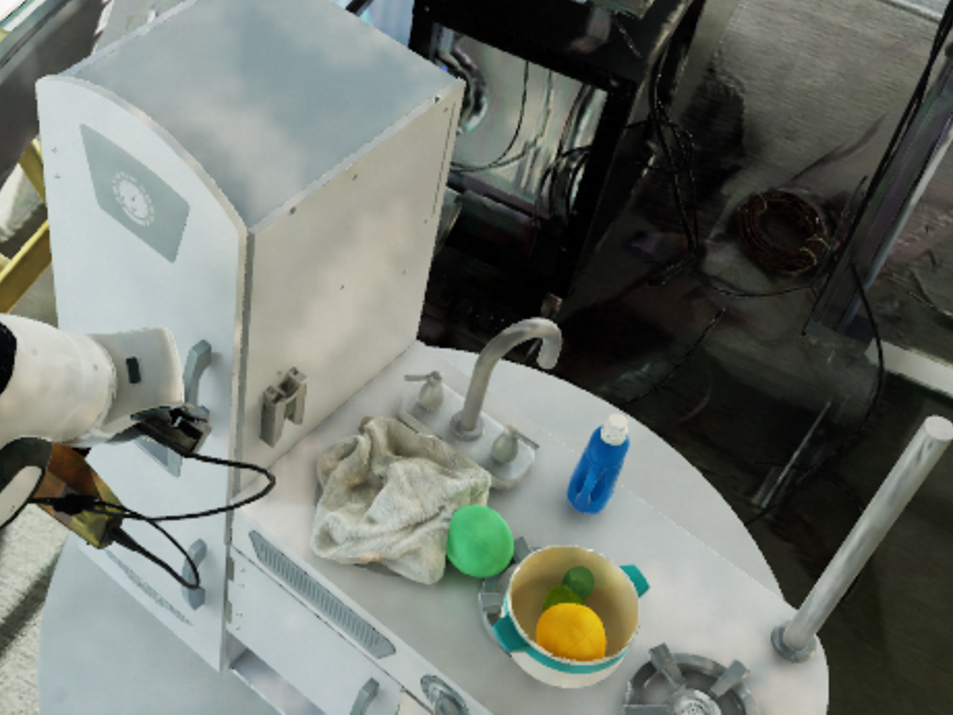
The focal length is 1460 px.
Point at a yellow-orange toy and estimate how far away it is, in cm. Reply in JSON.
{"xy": [583, 631], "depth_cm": 131.1}
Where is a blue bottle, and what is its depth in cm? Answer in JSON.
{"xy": [597, 467], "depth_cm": 144.0}
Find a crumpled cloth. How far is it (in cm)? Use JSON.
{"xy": [365, 490], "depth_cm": 150.3}
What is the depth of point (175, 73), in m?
1.31
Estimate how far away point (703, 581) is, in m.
1.47
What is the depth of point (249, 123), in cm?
127.7
